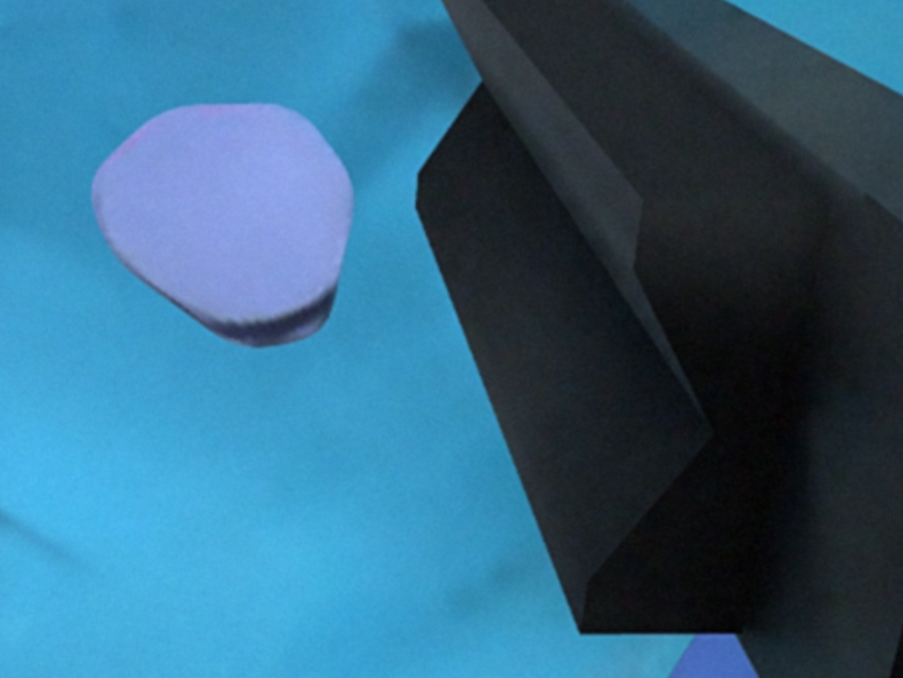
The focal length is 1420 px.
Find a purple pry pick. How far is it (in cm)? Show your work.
Location: (282, 217)
Edge pixels: (133, 134), (337, 282)
Size in the image = sqrt((337 - 133)^2 + (282 - 134)^2) = 252 px
Actual size: about 2.1 cm
Distance from the camera = focal length * actual size / size in the image = 1420 * 2.1 / 252 = 11.8 cm
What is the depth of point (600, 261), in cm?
7.7
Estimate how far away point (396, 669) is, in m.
0.125
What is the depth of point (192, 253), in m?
0.119
